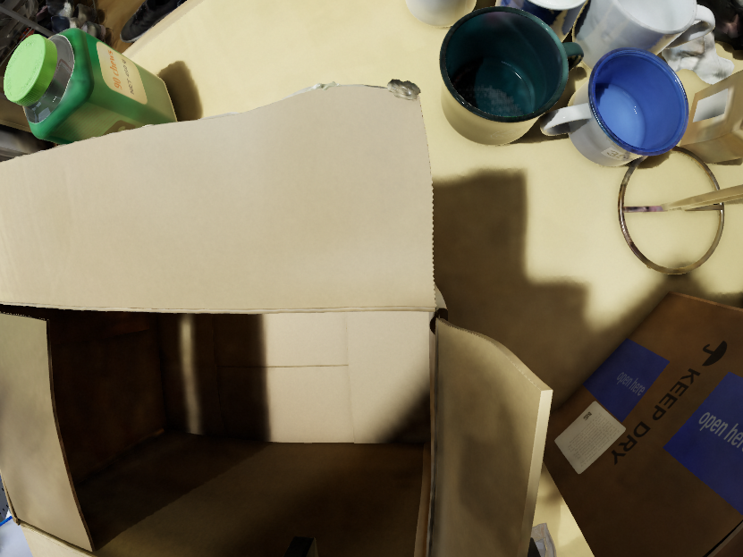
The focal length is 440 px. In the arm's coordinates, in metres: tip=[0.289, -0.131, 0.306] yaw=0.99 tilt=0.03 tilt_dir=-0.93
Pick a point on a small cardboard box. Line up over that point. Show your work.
Small cardboard box: pixel (719, 108)
Spot straight below the gripper: (426, 355)
Offset right in the image ≈ 0.292 m
Offset up in the image ≈ 0.241 m
Image right, in the arm's axes = (cos(yaw), sin(yaw)) = (cos(0.99), sin(0.99)) = (0.549, 0.836)
Image up, in the arm's axes = (-sin(yaw), cos(yaw)) = (-0.836, 0.549)
Move = offset right × image right + offset up × image up = 0.292 × (0.549, 0.836) + 0.241 × (-0.836, 0.549) = (-0.041, 0.376) m
Target = tip + move = (0.289, -0.131) + (-0.041, 0.376) = (0.248, 0.245) m
Distance to move = √((-0.041)² + 0.376²) = 0.378 m
Lined up before the move (within 0.02 m)? 0.378 ≥ 0.02, so no
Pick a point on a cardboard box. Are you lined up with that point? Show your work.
Cardboard box: pixel (172, 390)
Spot straight below the gripper: (426, 355)
Offset right in the image ≈ -0.281 m
Offset up in the image ≈ -0.055 m
Image right, in the arm's axes = (cos(yaw), sin(yaw)) = (cos(0.99), sin(0.99)) = (0.549, 0.836)
Image up, in the arm's axes = (-sin(yaw), cos(yaw)) = (-0.836, 0.549)
Move = offset right × image right + offset up × image up = -0.281 × (0.549, 0.836) + (-0.055) × (-0.836, 0.549) = (-0.108, -0.265) m
Target = tip + move = (0.289, -0.131) + (-0.108, -0.265) = (0.181, -0.396) m
Distance to move = √((-0.108)² + (-0.265)²) = 0.286 m
Lined up (within 0.02 m)? 0.286 ≥ 0.02, so no
